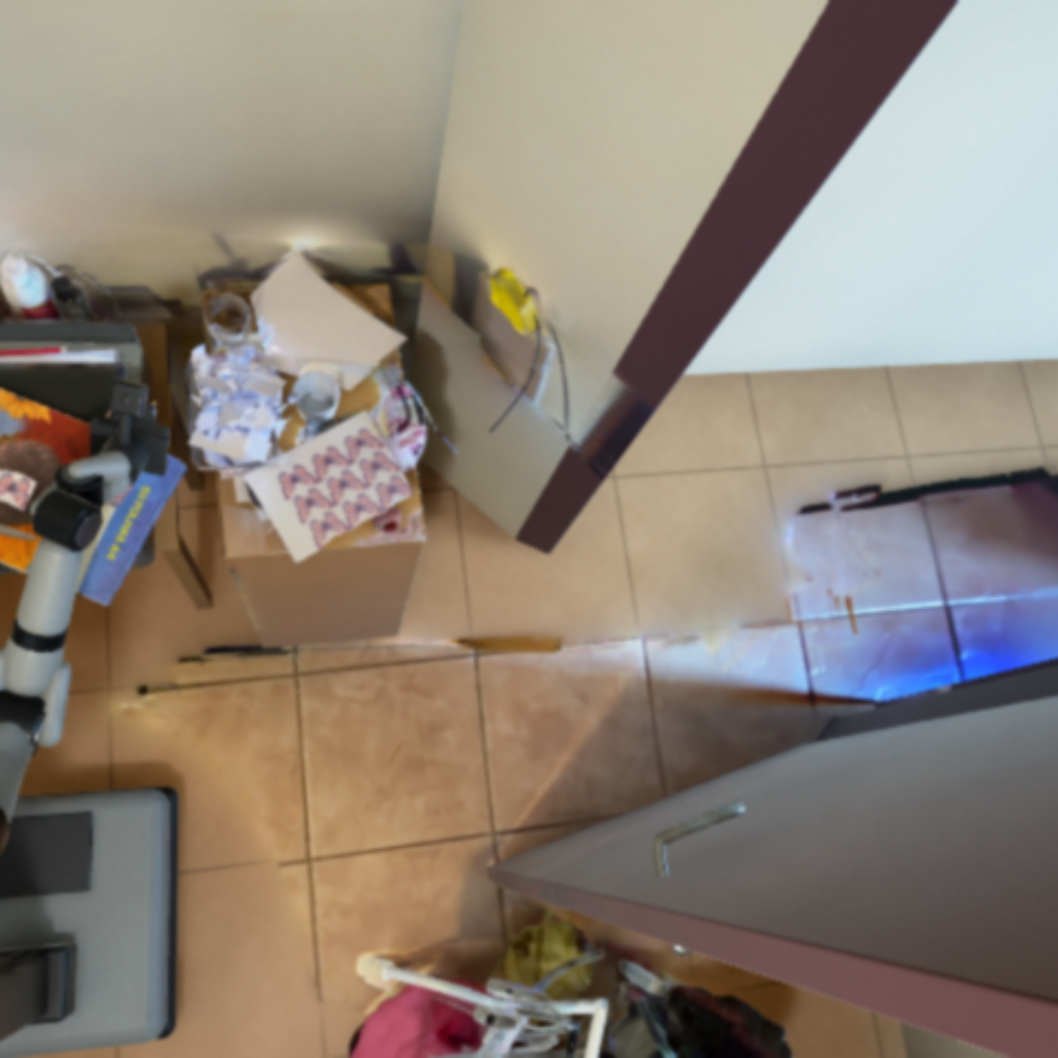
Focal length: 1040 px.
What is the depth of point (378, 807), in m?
2.345
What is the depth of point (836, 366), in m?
2.850
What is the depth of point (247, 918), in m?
2.239
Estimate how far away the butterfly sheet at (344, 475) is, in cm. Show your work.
True span ≈ 21.0 cm
Edges: (271, 519), (389, 449)
Span in the image = √((389 - 271)² + (519 - 449)²) = 137 px
Distance = focal length × true span / span in the image = 1040 × 21.0 / 137 = 159.4 cm
